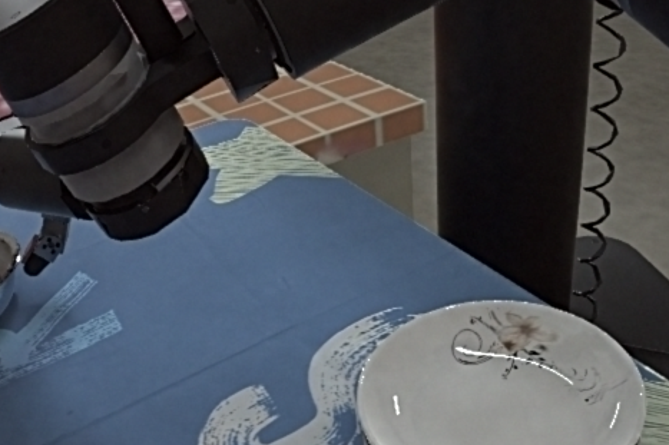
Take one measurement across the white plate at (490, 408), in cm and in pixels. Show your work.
True size: about 17.2 cm
Edges: (356, 402), (645, 402)
Apparent size = 645 - 356 = 289 px
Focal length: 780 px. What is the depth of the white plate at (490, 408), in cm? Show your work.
Depth = focal length * true size / apparent size = 780 * 17.2 / 289 = 46.4 cm
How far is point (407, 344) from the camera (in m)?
0.508
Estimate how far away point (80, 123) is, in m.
0.323
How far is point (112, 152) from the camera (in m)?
0.333
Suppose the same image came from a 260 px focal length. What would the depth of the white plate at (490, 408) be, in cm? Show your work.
Depth = focal length * true size / apparent size = 260 * 17.2 / 289 = 15.5 cm
